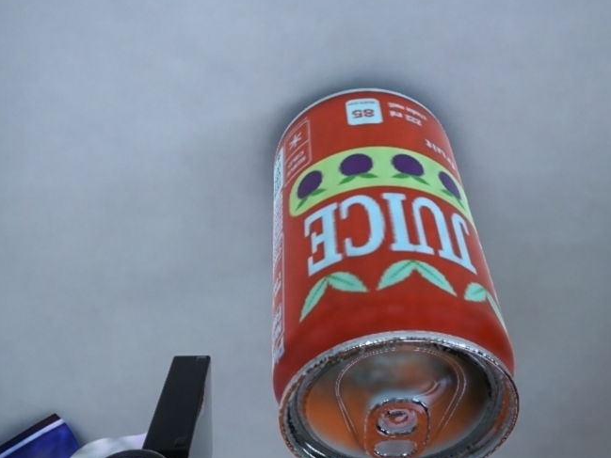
Input: What is the Euclidean distance between the surface at (x=586, y=386) and the red can @ (x=397, y=384)? (in mm) Answer in JSON.
Output: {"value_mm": 193}
Input: What's the camera depth reading for the red can @ (x=397, y=384)? (in mm) Answer in JSON.
Output: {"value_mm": 171}
Input: For my depth test, please say which of the surface at (x=245, y=354) and the surface at (x=491, y=34) is the farther object. Answer in JSON.
Output: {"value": "surface at (x=245, y=354)"}
